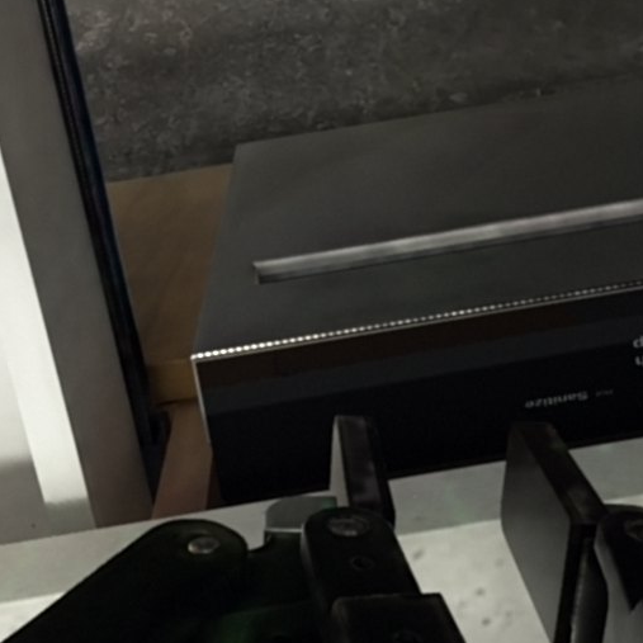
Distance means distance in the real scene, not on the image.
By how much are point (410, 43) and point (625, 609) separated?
0.974 meters

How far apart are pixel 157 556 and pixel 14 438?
279 millimetres

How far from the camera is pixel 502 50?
102.9cm

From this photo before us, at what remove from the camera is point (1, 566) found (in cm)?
22.7

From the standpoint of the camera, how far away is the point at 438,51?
3.364 feet

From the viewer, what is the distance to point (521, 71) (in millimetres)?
1038

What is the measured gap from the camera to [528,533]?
0.507ft

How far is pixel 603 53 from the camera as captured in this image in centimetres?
103.7

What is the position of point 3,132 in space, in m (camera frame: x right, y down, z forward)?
(-0.086, -0.051, 0.254)

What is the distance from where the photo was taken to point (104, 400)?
0.322m

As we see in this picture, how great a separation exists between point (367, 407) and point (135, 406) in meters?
0.126

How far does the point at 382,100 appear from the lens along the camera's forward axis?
103.8 cm

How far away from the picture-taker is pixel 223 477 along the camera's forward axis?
27.5cm

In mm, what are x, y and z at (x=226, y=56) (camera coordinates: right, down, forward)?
(-103, -288, 1013)

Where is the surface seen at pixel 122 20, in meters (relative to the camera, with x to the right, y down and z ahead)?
(-0.212, -0.321, 0.996)

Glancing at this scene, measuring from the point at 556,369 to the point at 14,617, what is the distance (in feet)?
0.518
